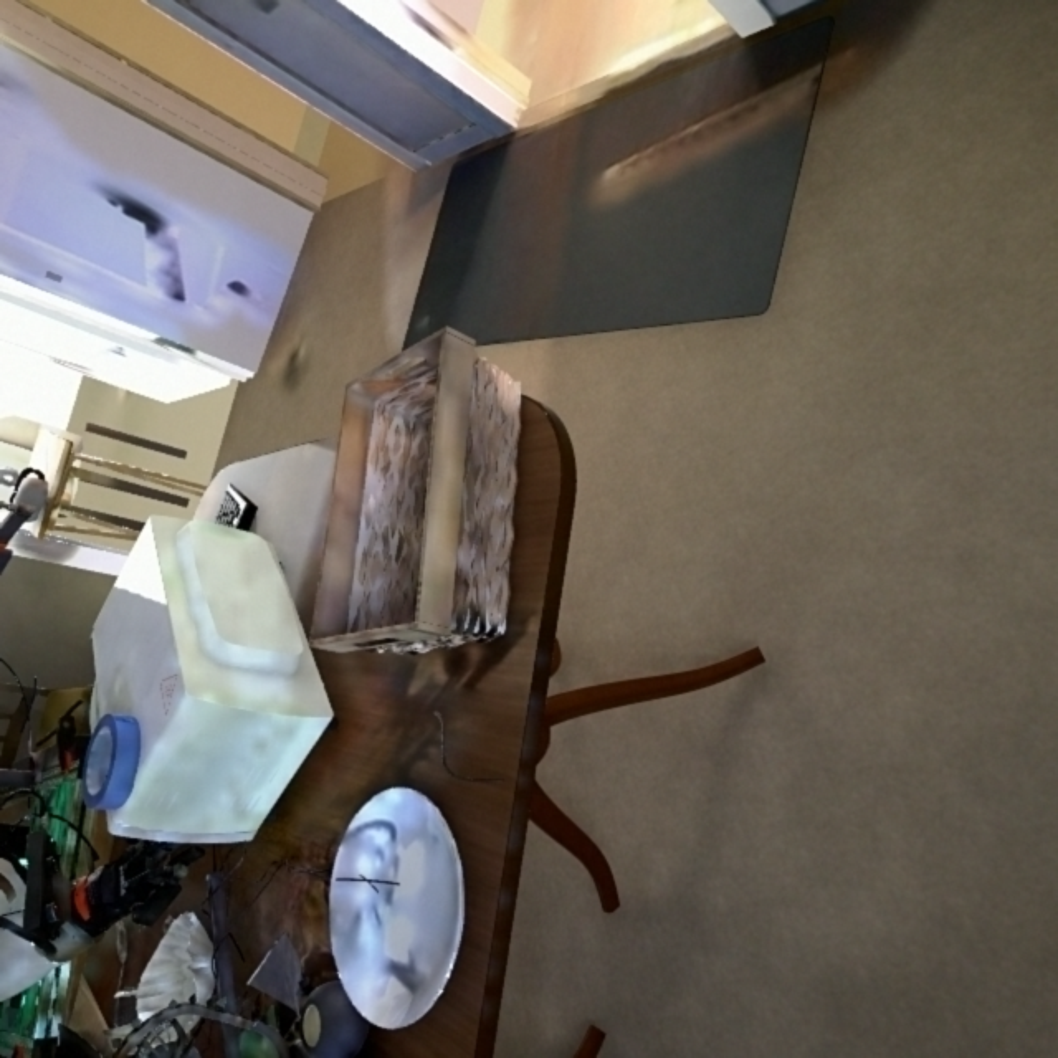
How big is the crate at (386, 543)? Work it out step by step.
Physical size ≈ 33.8 cm
Edges: (404, 652), (451, 329)
Apparent size = √((451 − 404)² + (652 − 329)²) = 326 px
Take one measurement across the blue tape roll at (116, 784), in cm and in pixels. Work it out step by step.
Physical size ≈ 10.6 cm
Edges: (103, 809), (119, 714)
Apparent size = √((119 − 103)² + (809 − 714)²) = 96 px
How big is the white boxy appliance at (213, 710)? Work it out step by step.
Physical size ≈ 40.9 cm
Edges: (211, 842), (218, 524)
Apparent size = √((218 − 211)² + (842 − 524)²) = 318 px
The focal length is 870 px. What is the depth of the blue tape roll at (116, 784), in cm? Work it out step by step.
Distance from the camera = focal length × physical size / apparent size = 870 × 10.6 / 96 = 96.1 cm
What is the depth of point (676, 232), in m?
1.949
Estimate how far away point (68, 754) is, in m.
1.688
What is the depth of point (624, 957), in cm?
159.1
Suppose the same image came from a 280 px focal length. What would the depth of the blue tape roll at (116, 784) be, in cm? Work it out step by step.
Distance from the camera = focal length × physical size / apparent size = 280 × 10.6 / 96 = 30.9 cm
